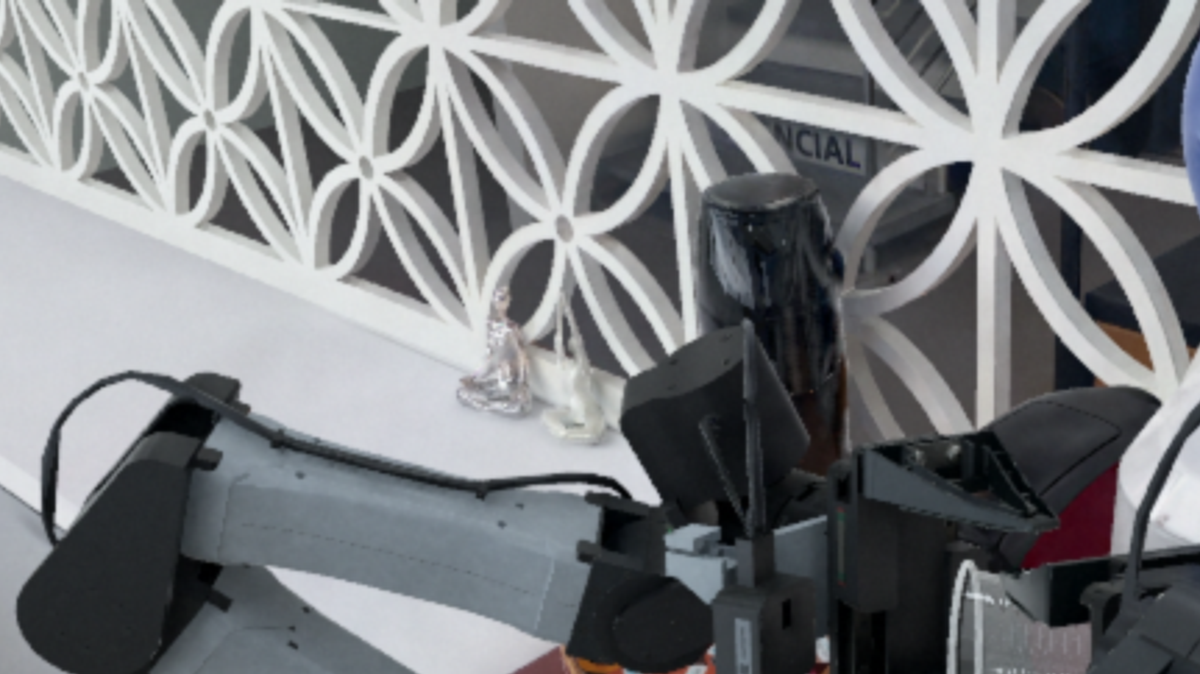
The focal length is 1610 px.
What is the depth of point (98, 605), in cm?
72.0
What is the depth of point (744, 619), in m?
0.628
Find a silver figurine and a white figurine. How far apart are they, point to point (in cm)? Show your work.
Silver figurine: at (516, 388), depth ≈ 163.0 cm
White figurine: at (591, 430), depth ≈ 155.5 cm
Difference across the image ≈ 9.8 cm
Depth difference = 163.0 - 155.5 = 7.5 cm
Total distance = √(difference across the image² + depth difference²) = √(9.8² + 7.5²) = 12.3 cm
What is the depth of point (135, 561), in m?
0.710
